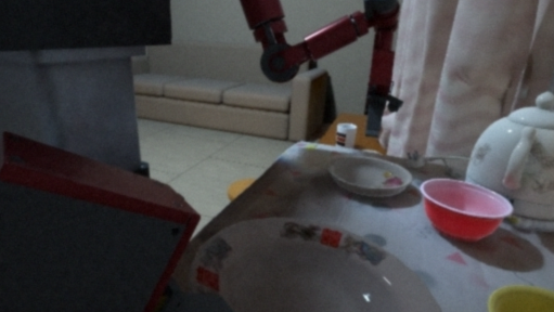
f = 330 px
From the white power cord at (420, 161) to the bowl at (461, 215) it is 11 inches.
In the real scene, the white ceramic kettle at (530, 157) and the white rose pattern plate at (348, 167) are separated by 12 inches, point to point.
The distance of point (411, 158) from point (40, 14) is about 28 inches.
